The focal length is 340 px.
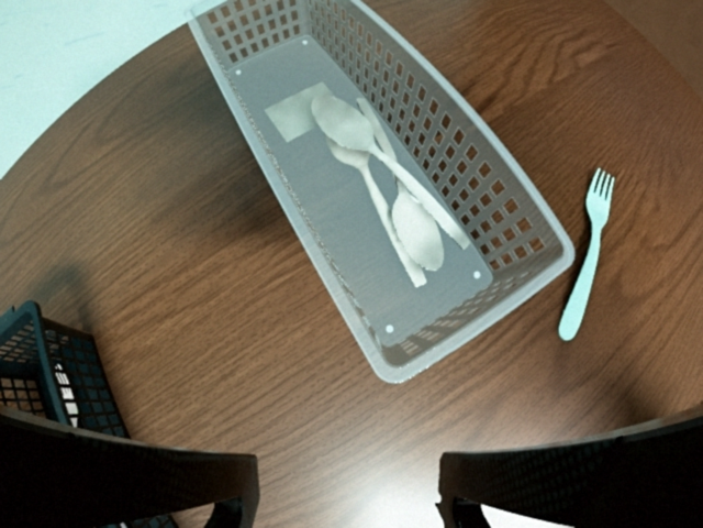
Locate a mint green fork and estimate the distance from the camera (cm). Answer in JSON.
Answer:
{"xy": [580, 297], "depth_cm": 23.3}

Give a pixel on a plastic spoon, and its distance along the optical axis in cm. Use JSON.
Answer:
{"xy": [334, 125], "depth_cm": 26.1}

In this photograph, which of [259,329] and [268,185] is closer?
[259,329]

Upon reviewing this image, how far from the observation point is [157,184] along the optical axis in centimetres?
27.7

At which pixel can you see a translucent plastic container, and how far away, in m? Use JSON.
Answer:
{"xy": [291, 75], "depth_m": 0.300}

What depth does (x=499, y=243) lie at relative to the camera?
0.831 feet

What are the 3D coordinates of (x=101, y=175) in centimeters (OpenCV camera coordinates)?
(-25.9, -9.2, 28.4)

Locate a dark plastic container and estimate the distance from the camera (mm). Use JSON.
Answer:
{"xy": [91, 408], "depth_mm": 194}

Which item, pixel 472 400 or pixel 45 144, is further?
pixel 45 144

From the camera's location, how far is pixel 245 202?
268mm

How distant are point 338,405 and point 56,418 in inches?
11.09

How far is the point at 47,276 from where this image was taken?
0.26 meters

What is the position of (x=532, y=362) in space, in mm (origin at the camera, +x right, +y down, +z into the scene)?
(137, 75, 230)

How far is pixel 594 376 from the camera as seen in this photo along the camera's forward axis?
0.22 meters

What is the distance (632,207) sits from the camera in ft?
0.85

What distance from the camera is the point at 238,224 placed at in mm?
264

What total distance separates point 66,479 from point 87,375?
27.5 centimetres

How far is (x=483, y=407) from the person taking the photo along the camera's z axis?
22.4 cm

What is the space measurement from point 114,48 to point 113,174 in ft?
0.62

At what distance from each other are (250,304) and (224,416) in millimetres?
88

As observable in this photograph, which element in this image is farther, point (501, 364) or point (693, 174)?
point (693, 174)
